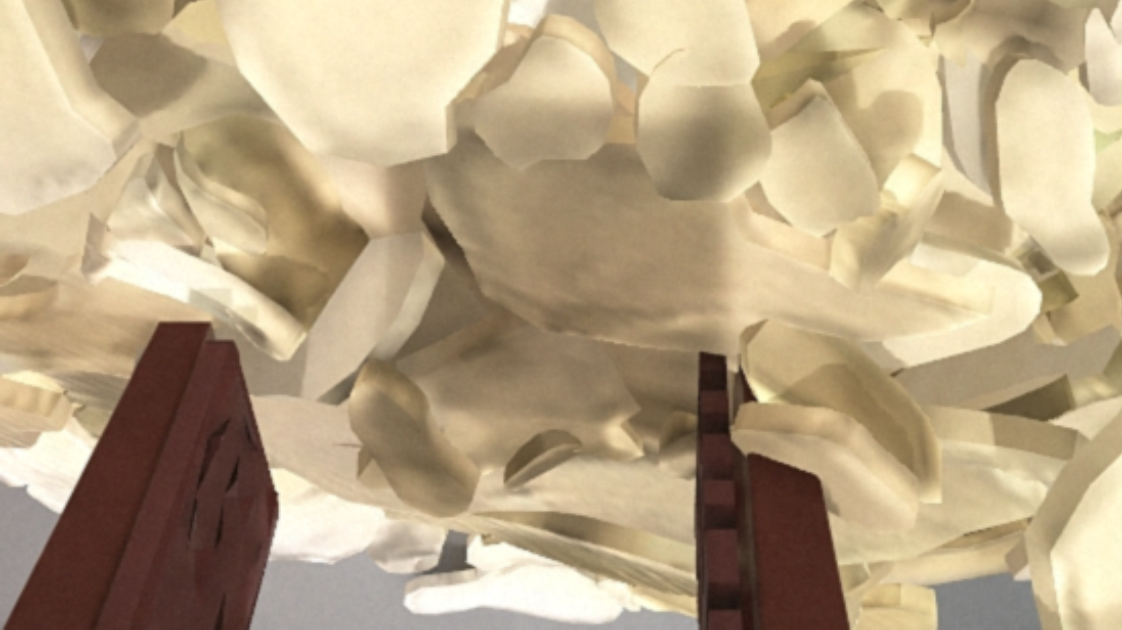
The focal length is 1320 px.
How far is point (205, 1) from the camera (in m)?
0.086
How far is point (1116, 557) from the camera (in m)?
0.088
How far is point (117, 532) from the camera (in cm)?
8.5
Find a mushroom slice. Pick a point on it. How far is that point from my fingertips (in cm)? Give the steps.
Where the fingertips would meet: at (484, 424), depth ≈ 10.6 cm
Mushroom slice: at (463, 420), depth ≈ 11.4 cm
Forward = object depth - fingertip depth = 11.4 - 10.6 = 0.8 cm
Right of the fingertips ≈ -0.3 cm
Down from the fingertips ≈ 0.1 cm
Total distance = sqrt(forward^2 + right^2 + down^2) = sqrt(0.8^2 + (-0.3)^2 + 0.1^2) = 0.9 cm
